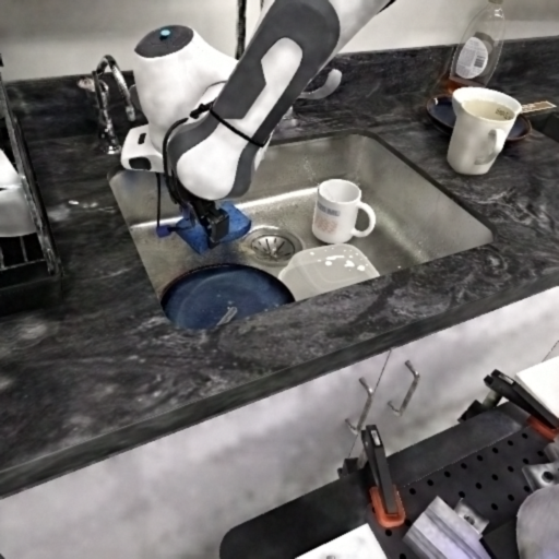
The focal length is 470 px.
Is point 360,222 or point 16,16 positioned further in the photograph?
point 360,222

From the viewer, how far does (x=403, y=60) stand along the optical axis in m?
1.057

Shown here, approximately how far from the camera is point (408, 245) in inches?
35.81

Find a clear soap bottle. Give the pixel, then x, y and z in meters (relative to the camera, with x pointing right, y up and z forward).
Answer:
[470,57], at (0.433, 0.505, 1.067)

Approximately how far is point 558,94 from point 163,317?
47.35 inches

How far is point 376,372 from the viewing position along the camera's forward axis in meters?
0.630

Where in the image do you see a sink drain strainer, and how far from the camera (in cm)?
[261, 249], 90.8 cm

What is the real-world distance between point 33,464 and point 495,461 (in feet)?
1.653

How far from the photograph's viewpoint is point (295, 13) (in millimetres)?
373

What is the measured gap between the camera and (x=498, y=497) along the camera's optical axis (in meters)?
0.533

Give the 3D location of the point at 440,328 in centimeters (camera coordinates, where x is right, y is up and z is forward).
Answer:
(21.2, -6.4, 61.6)

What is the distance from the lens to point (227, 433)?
1.808ft

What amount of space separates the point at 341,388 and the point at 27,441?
36.1 cm

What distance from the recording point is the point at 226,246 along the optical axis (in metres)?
0.871

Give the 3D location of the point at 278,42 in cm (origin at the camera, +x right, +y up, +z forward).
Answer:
(0.0, 19.8, 39.0)

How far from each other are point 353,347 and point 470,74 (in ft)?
2.804

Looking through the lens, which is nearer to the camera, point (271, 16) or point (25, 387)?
point (271, 16)

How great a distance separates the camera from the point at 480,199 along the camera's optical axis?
0.796m

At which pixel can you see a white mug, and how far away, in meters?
[345, 207], 0.845 meters

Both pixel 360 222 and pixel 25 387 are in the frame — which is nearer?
pixel 25 387
